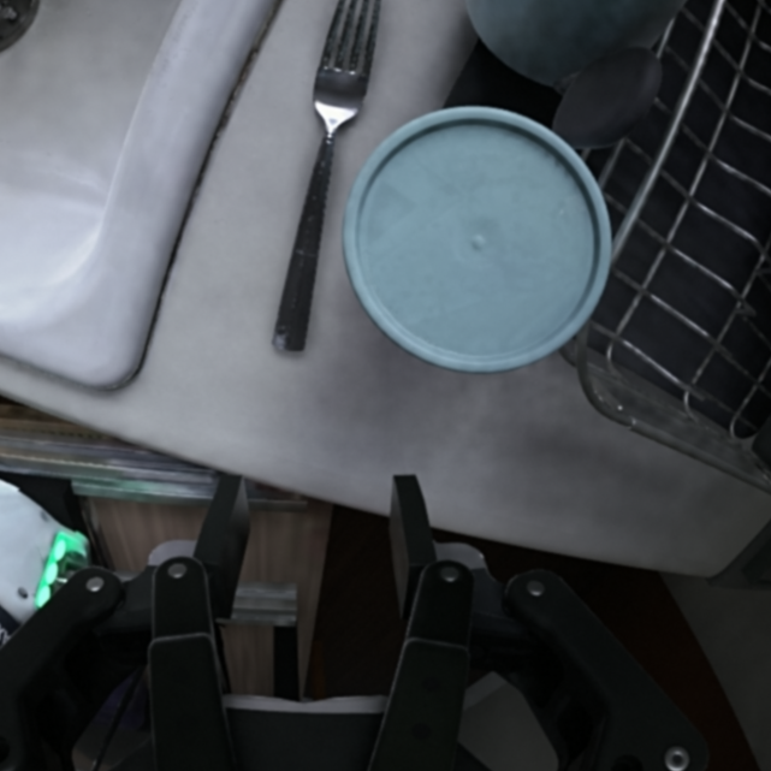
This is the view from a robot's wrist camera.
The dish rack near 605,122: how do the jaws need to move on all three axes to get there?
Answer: Should be 80 mm right, 116 mm up and 7 mm forward.
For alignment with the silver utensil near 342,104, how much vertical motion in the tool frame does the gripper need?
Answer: Target offset 137 mm up.
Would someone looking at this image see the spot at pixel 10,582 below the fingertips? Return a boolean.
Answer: True.
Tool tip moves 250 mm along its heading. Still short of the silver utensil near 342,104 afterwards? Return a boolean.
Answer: False
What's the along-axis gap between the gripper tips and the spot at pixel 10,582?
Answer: Something like 92 mm.
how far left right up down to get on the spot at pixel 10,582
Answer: Jog 262 mm left and 173 mm down.
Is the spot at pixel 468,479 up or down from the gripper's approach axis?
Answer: To aim directly at the spot at pixel 468,479, the end effector must shift, in its own frame, down.
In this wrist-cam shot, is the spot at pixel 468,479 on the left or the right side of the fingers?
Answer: I'd say right.
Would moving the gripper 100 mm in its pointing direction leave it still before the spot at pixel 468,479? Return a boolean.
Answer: True
